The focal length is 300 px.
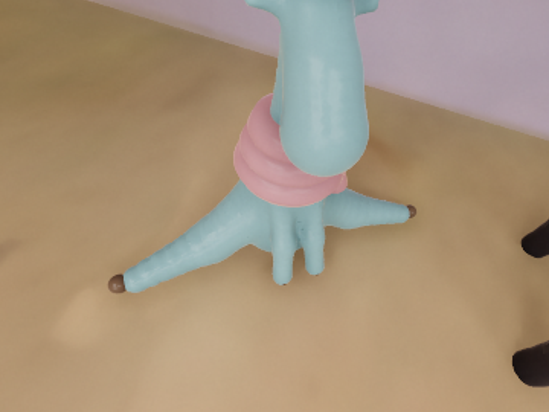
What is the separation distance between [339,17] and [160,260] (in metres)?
0.096

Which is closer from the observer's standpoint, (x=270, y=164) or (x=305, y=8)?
(x=305, y=8)

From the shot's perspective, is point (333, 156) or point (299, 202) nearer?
point (333, 156)

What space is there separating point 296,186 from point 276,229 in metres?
0.022

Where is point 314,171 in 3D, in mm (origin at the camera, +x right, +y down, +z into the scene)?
(10, -8, 70)

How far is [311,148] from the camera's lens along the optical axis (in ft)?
0.211

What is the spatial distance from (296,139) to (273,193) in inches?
1.13

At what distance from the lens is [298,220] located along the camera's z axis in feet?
0.357

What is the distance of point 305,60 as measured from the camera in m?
0.059

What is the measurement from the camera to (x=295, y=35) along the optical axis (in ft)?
0.197

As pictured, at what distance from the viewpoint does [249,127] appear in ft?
0.292

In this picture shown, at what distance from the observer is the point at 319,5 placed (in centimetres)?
5.7

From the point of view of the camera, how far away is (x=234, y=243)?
0.116m

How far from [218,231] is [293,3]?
7.8cm

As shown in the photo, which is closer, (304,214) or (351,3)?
(351,3)

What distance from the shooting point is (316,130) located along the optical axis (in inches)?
2.46

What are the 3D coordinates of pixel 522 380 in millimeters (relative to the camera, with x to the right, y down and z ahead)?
(95, 67, 105)
